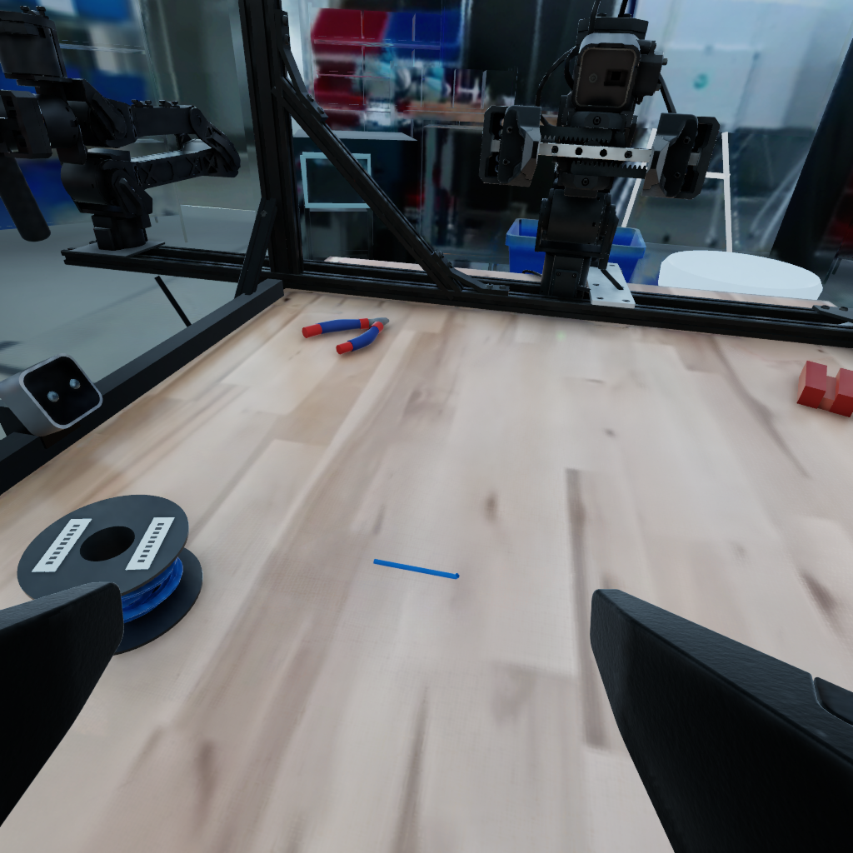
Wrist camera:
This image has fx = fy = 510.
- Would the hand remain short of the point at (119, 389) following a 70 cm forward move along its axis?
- No
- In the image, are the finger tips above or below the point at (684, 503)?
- Below.
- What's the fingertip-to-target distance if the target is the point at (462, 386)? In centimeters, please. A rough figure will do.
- 39 cm.
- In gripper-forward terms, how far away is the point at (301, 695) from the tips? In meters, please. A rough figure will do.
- About 0.12 m.
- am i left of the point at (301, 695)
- No
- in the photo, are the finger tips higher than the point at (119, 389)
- No.
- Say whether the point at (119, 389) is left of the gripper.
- Yes
